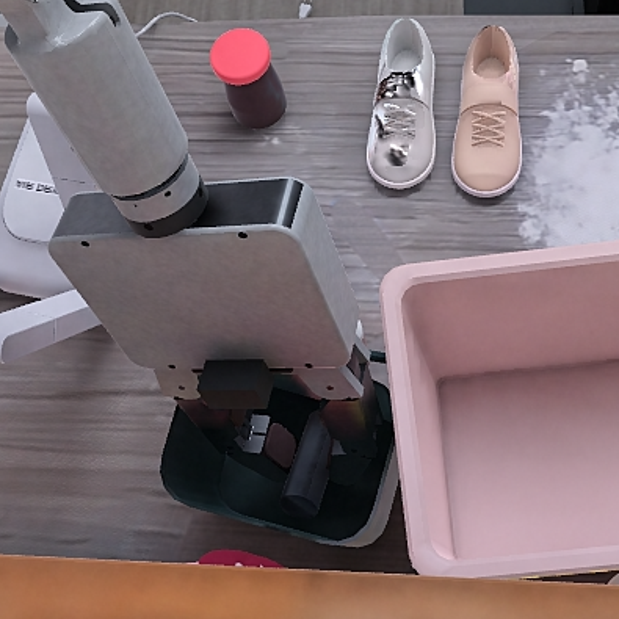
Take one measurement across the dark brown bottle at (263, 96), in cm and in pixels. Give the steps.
Actual size ≈ 5.4 cm
Edges: (232, 111), (283, 88)
Apparent size = sqrt((283 - 232)^2 + (111 - 88)^2) = 56 px
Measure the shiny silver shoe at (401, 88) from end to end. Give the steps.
Actual size ≈ 15.9 cm
Edges: (401, 18), (401, 187)
Apparent size = 187 - 18 = 169 px
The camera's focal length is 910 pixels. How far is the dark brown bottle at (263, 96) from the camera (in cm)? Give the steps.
Distance from the camera = focal length * actual size / apparent size = 910 * 5.4 / 56 = 87.8 cm
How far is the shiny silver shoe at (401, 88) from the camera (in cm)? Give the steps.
Distance from the camera = focal length * actual size / apparent size = 910 * 15.9 / 169 = 85.6 cm
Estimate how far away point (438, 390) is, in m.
0.788
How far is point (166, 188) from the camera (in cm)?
46.6
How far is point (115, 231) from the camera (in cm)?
50.3
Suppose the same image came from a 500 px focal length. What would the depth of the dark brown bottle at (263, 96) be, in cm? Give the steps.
Distance from the camera = focal length * actual size / apparent size = 500 * 5.4 / 56 = 48.2 cm
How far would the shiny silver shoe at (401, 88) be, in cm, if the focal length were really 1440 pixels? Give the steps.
Distance from the camera = focal length * actual size / apparent size = 1440 * 15.9 / 169 = 135.5 cm
